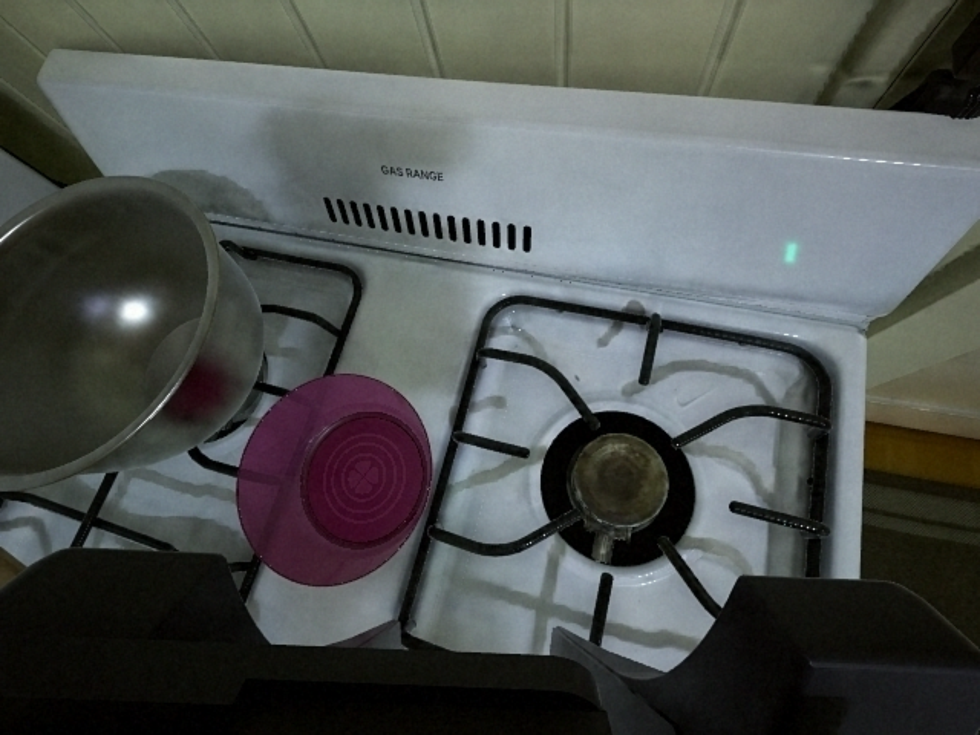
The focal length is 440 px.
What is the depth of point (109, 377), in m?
0.311
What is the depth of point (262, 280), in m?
0.395
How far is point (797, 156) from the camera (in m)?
0.220
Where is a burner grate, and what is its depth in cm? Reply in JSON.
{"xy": [816, 530], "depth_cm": 23.0}
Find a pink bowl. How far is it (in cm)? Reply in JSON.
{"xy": [342, 480], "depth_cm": 30.2}
